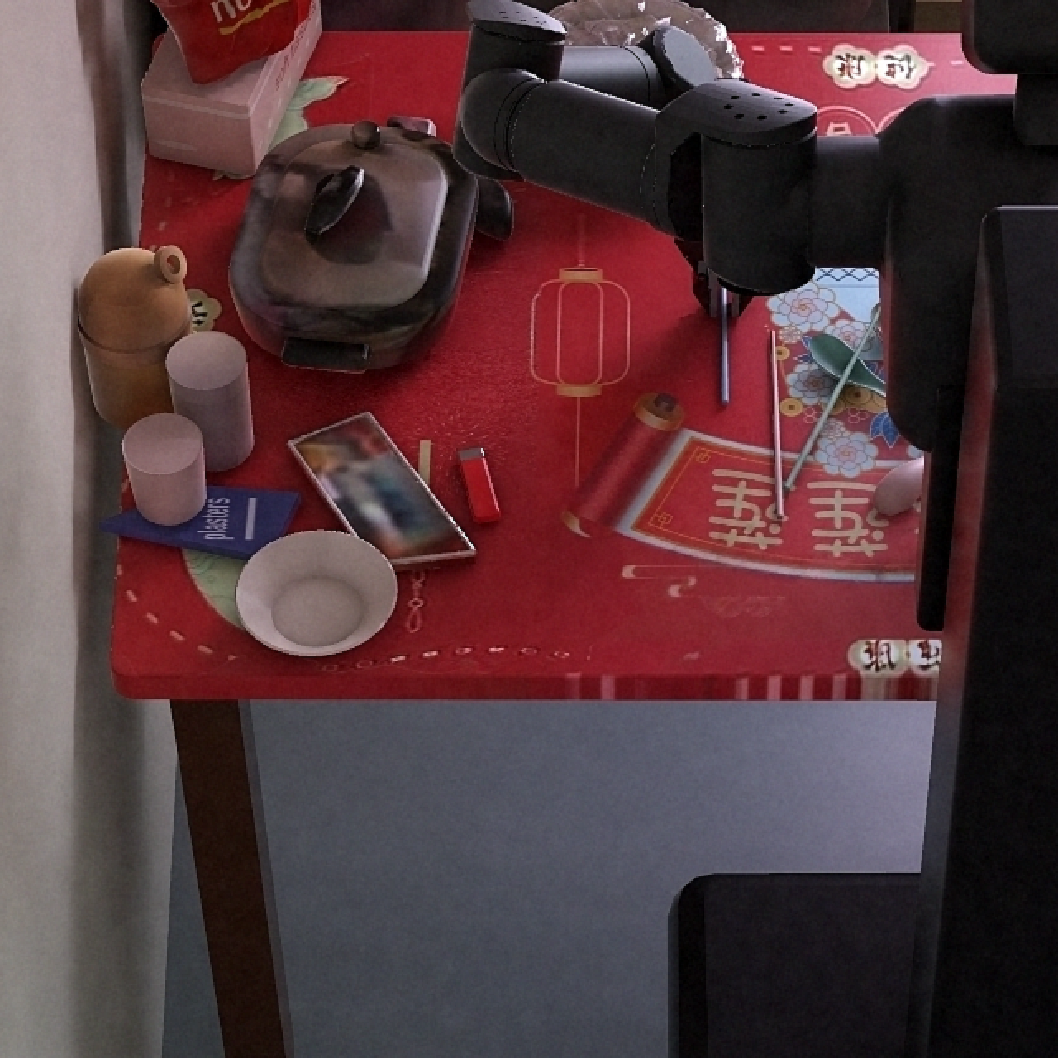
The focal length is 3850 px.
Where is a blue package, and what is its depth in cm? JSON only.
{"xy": [243, 509], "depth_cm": 338.6}
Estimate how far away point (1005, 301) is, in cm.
264.7
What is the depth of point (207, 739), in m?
3.422
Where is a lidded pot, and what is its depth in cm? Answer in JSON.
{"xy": [407, 323], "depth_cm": 346.6}
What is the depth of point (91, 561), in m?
3.442
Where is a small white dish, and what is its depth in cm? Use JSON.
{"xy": [351, 576], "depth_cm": 334.6}
